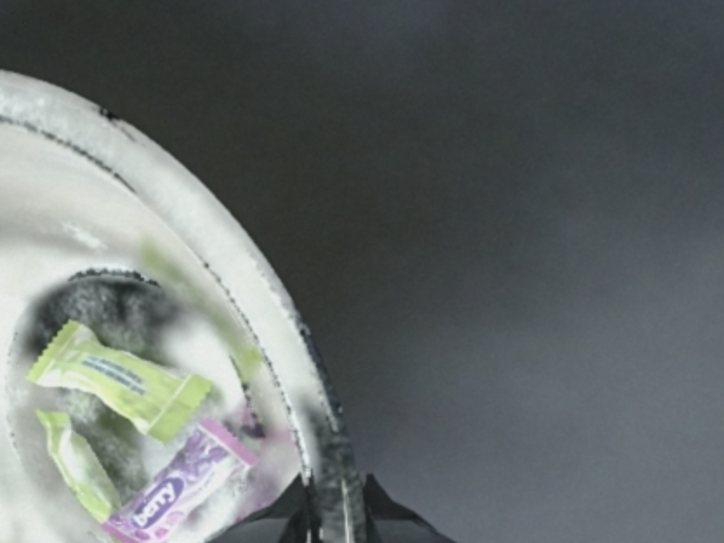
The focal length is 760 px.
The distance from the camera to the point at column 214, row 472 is twenty-seven centimetres.
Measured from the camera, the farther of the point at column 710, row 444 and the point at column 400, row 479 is the point at column 400, row 479.
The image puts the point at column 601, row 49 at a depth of twenty-six centimetres.
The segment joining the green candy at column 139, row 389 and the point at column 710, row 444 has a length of twenty-one centimetres.
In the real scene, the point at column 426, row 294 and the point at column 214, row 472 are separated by ten centimetres, point to point.
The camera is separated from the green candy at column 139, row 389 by twenty-seven centimetres.
